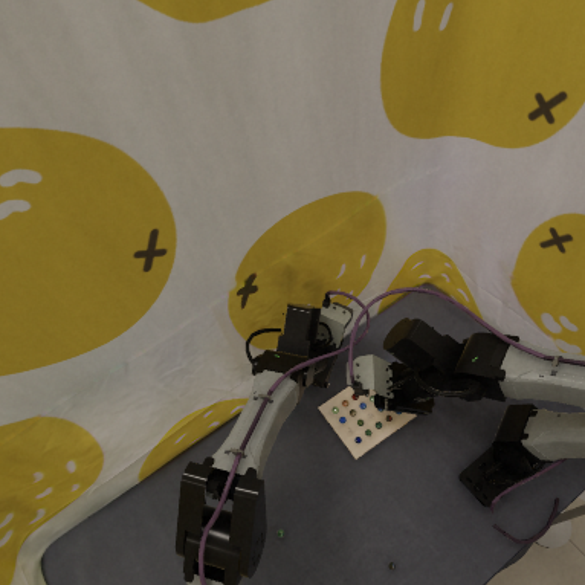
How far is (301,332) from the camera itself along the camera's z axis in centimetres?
71.9

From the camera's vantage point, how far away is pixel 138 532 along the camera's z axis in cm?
81.2

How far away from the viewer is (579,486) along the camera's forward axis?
0.76 m

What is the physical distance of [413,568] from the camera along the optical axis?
0.72 meters

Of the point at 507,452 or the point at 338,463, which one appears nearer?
the point at 507,452

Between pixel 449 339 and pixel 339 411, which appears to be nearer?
pixel 449 339

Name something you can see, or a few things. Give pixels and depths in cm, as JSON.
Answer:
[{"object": "light wood board", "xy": [367, 416], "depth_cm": 87.4}]

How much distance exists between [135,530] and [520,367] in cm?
71.9

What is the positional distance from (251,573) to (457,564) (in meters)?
0.41

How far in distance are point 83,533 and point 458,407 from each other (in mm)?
751

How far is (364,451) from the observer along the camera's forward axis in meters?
0.84

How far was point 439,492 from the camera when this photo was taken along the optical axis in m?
0.79

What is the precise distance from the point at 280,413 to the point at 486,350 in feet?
0.92

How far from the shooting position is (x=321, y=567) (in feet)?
2.44

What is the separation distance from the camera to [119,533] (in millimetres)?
815

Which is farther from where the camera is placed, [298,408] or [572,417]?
[298,408]

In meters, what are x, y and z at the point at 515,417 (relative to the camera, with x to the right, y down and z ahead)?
(0.343, 0.199, 0.690)

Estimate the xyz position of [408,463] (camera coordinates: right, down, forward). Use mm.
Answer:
(215, 324, 821)
